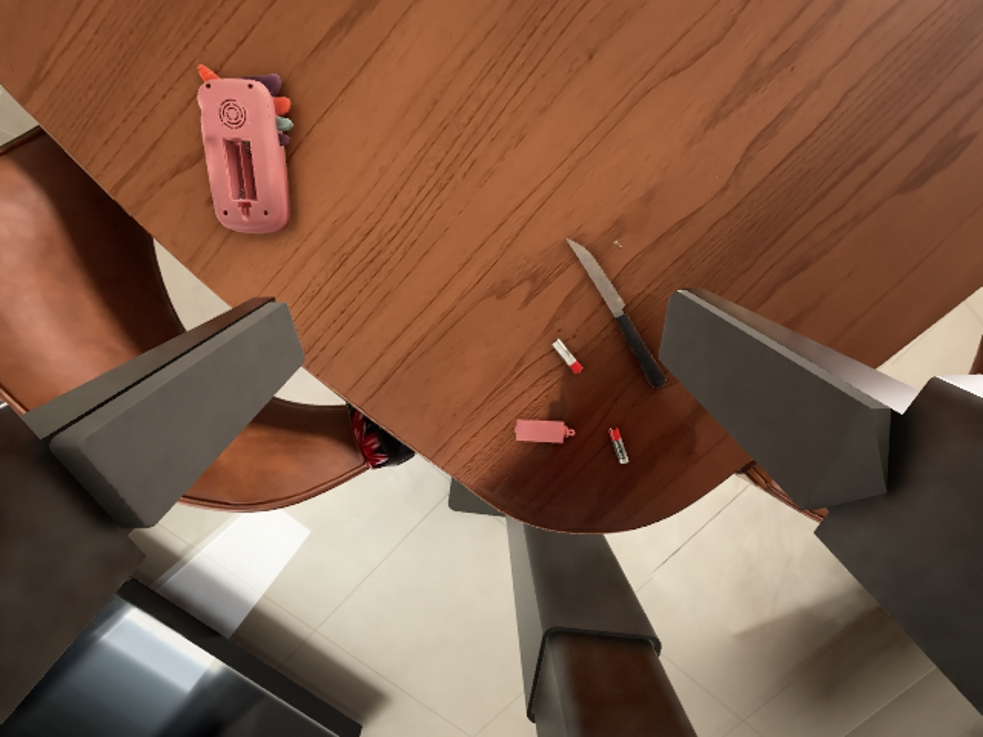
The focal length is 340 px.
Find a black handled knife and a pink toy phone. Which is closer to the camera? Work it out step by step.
Black handled knife: pixel (607, 292), depth ≈ 36.2 cm
Pink toy phone: pixel (238, 160), depth ≈ 32.3 cm
Compare the depths: 32.3 < 36.2
Closer to the camera: pink toy phone
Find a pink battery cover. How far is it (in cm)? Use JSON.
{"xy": [522, 427], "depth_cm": 38.8}
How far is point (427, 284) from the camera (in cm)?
36.0
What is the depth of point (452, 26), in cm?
31.7
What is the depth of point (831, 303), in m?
0.374
